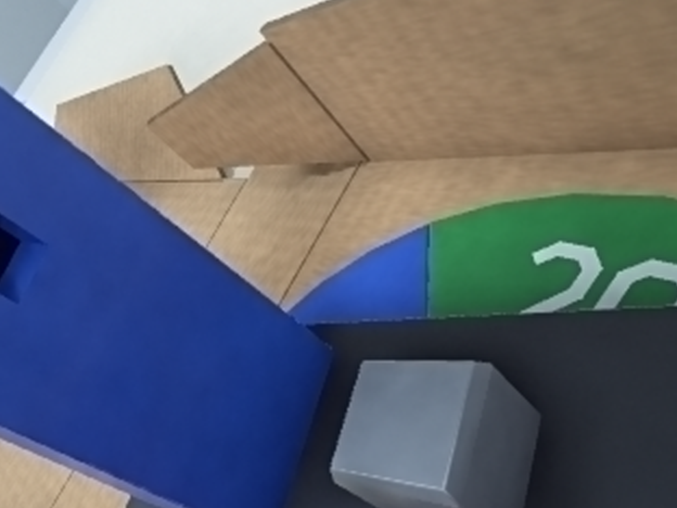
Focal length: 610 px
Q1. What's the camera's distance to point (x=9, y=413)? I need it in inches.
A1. 2.1

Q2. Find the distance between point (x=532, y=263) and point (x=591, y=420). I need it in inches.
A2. 1.2

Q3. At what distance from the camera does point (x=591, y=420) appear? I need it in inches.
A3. 2.6

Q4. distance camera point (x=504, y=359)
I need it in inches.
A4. 3.0

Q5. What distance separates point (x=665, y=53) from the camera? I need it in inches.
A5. 4.0

